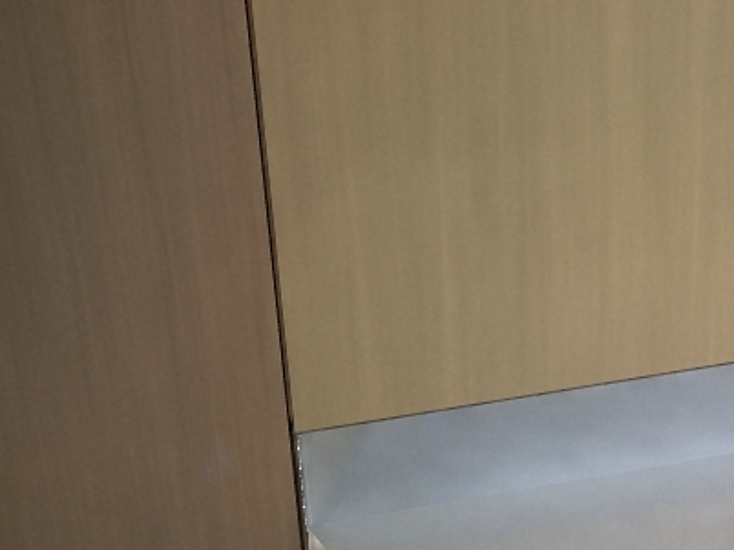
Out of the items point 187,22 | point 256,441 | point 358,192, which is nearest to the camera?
point 187,22

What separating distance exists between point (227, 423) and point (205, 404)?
1.9 centimetres

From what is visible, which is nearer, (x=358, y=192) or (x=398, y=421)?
(x=358, y=192)

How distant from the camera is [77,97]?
2.779 ft

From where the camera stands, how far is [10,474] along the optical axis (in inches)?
37.00

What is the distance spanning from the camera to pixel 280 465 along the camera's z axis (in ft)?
3.196

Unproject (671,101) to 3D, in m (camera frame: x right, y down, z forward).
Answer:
(0.175, -0.100, 0.917)

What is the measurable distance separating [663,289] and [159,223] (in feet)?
1.019

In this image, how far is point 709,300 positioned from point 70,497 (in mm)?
407

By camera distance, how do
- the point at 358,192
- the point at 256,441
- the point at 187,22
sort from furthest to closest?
the point at 256,441
the point at 358,192
the point at 187,22

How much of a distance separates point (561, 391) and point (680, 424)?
0.288ft

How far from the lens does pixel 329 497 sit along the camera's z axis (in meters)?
0.992

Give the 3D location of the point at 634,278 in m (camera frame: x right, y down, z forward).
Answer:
(0.162, 0.002, 0.965)

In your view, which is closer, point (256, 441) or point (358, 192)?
point (358, 192)

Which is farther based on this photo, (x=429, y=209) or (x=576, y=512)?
(x=576, y=512)

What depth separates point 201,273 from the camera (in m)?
0.907

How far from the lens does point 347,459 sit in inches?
38.66

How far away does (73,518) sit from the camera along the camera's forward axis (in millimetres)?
962

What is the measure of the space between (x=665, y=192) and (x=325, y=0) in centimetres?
24.0

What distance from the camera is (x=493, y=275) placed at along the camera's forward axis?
3.100 feet

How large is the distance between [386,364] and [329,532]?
0.389ft

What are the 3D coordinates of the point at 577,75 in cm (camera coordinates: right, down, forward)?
(11.9, -11.2, 89.9)

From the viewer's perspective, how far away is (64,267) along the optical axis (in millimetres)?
889
